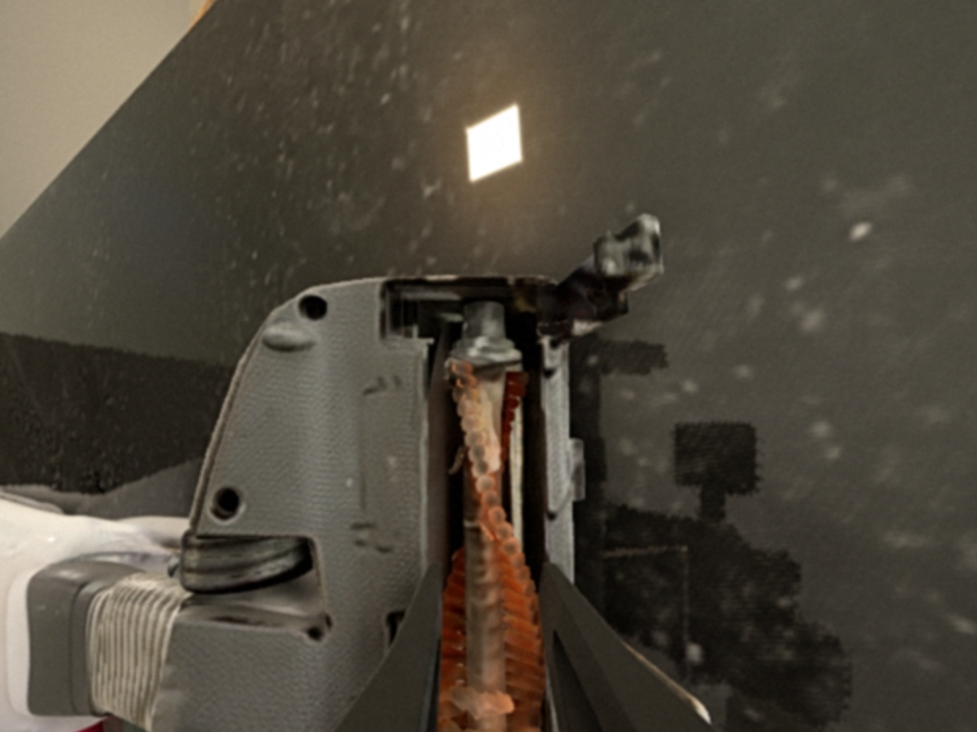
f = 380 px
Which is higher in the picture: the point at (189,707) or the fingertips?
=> the fingertips
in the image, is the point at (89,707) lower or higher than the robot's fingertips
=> lower
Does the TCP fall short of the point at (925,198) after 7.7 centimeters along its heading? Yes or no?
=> no
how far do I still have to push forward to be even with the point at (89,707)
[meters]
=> around 0.007 meters
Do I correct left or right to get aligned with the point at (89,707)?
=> left
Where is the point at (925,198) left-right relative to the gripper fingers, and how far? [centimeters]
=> 10.7 centimeters to the right
